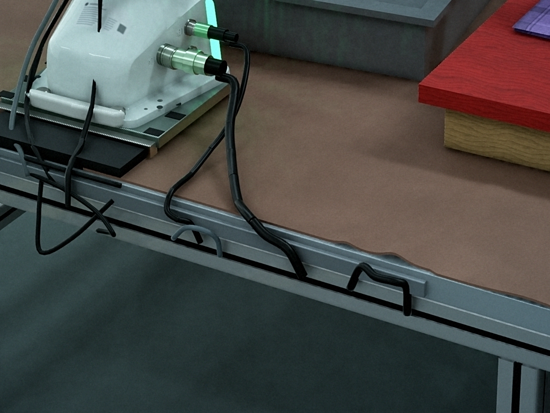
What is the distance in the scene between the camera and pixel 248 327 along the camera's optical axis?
131.02 inches

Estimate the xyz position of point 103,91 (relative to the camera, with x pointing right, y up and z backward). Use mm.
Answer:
(-171, 114, -2220)

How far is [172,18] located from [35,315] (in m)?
1.20

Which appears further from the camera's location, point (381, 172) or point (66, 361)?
point (66, 361)

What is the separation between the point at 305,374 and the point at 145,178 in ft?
3.61

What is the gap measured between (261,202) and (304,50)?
0.31m

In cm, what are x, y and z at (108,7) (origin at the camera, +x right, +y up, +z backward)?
(-16.7, 19.8, -223.1)

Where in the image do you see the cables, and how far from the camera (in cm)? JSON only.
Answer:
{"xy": [200, 163], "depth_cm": 216.8}

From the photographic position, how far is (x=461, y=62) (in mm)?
2205

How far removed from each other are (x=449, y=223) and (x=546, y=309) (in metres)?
0.16

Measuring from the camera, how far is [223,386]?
319.3cm

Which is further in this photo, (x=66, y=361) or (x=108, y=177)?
(x=66, y=361)

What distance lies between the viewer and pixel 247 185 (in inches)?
84.66

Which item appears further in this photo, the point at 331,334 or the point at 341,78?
the point at 331,334

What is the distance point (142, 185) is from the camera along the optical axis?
7.068 ft

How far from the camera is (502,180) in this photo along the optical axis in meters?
2.15

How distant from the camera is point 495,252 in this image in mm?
2035

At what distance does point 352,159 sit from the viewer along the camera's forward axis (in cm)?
219.3
